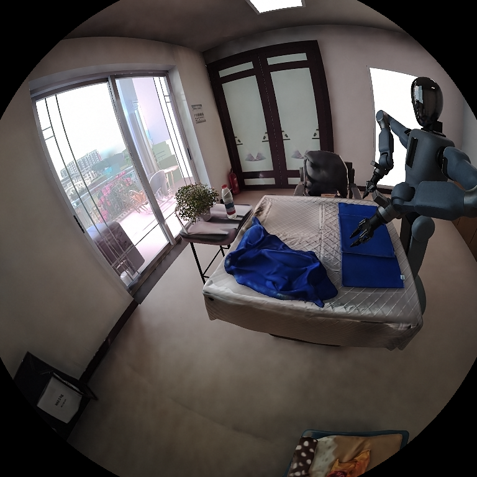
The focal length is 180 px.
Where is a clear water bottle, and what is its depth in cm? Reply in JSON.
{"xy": [230, 205], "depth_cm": 114.8}
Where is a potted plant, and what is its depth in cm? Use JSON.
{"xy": [204, 213], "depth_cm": 116.5}
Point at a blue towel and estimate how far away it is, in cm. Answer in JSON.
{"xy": [380, 268], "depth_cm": 62.4}
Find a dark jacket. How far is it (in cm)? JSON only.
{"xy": [329, 172], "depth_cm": 142.4}
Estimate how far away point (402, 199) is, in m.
0.415
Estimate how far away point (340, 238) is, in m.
0.837
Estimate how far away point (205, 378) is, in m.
1.023
